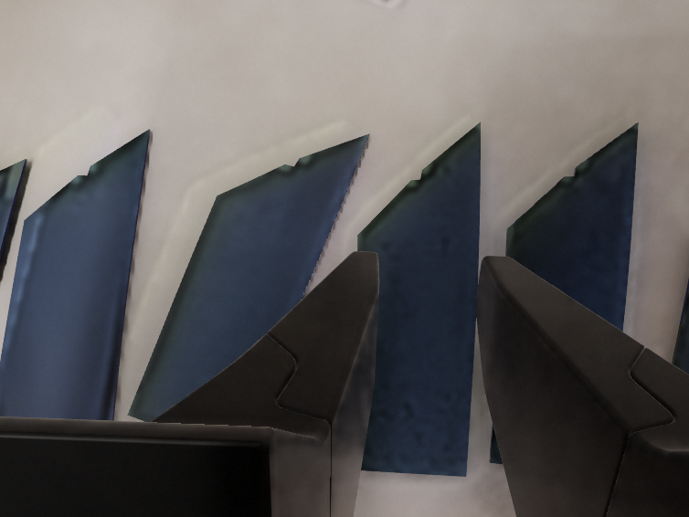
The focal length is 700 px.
In the real scene, the spot at pixel (181, 237) and the spot at pixel (481, 228) are separated by 2.3 inches, point to point.
In this image, the depth of the spot at pixel (24, 174) is roughly 5.4 inches.
The depth of the spot at pixel (181, 237) is 5.4 inches.
Of the two, the spot at pixel (337, 358) and the spot at pixel (481, 228), the farther is the spot at pixel (481, 228).
The spot at pixel (283, 177) is at a depth of 5.3 inches.
